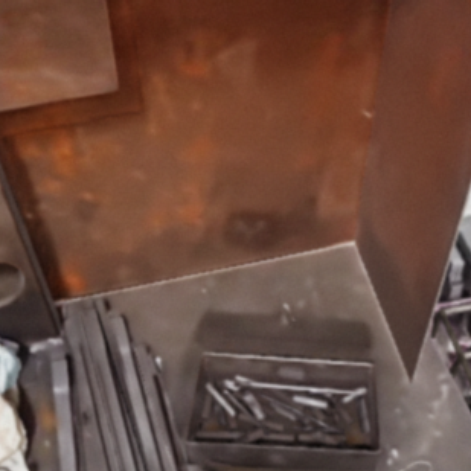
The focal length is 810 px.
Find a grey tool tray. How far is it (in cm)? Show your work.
Pixel: (302, 375)
Endpoints: (192, 408), (377, 420)
Size in pixels = sqrt((377 - 192)**2 + (420 - 408)**2) = 185 px
Real size ~ 17.9 cm
Depth = focal length * real size / size in pixels = 810 * 17.9 / 185 = 78.4 cm
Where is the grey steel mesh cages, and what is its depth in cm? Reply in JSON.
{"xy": [468, 371], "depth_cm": 98.1}
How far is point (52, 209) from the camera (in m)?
0.766
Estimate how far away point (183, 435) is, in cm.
79.7
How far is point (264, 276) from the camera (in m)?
0.917
